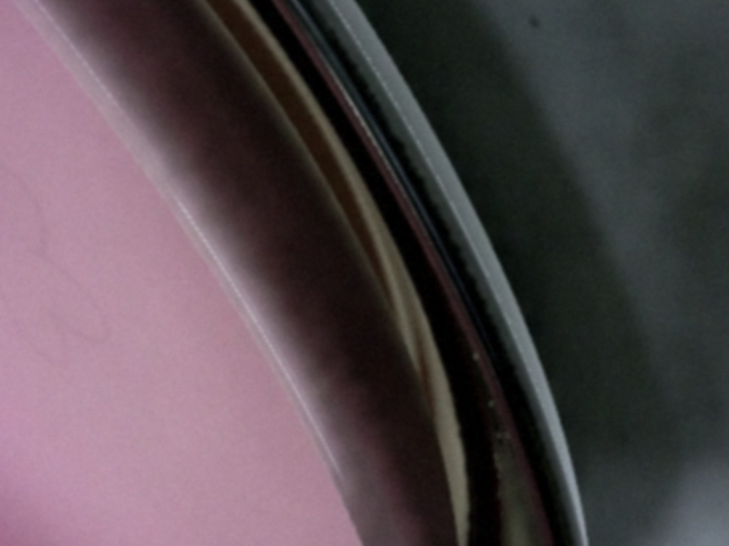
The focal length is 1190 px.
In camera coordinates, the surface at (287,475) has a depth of 17 cm.
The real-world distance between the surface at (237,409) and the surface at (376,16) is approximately 6 cm.
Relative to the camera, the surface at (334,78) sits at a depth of 9 cm.
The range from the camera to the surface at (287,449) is 16 cm.
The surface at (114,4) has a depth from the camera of 10 cm.
